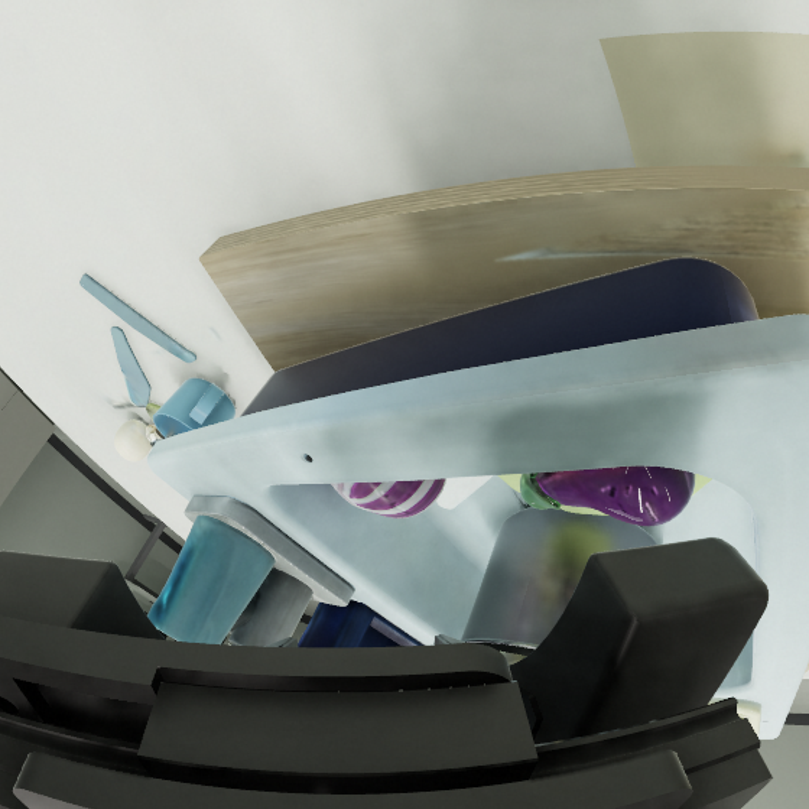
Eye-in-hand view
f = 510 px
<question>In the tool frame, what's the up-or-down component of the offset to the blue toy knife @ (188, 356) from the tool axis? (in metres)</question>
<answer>Go 0.026 metres up.</answer>
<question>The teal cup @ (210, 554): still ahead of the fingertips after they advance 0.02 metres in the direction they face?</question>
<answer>yep</answer>
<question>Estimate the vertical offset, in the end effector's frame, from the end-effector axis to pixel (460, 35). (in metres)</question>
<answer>Jog 0.184 metres up.</answer>
